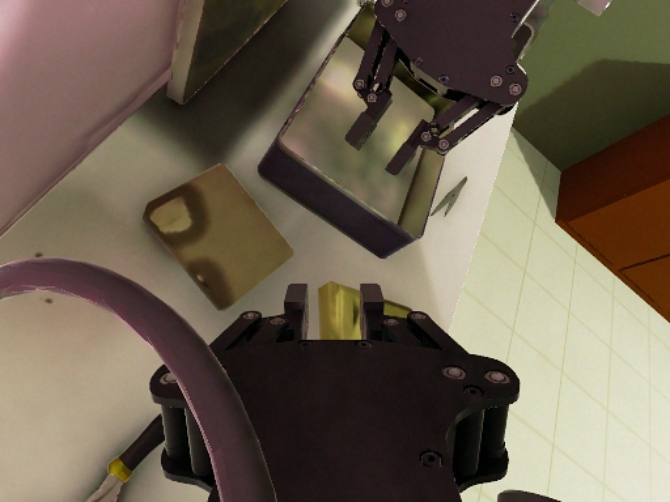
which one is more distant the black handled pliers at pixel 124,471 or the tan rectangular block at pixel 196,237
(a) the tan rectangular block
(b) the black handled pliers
a
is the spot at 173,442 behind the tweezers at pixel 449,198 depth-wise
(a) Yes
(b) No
b
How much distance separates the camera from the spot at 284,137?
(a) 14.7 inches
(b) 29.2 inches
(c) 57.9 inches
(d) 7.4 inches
a
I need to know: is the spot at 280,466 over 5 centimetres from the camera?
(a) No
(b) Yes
b
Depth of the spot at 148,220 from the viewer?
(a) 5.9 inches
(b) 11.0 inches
b
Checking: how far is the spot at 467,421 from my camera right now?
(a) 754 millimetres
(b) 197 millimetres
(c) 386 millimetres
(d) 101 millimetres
d
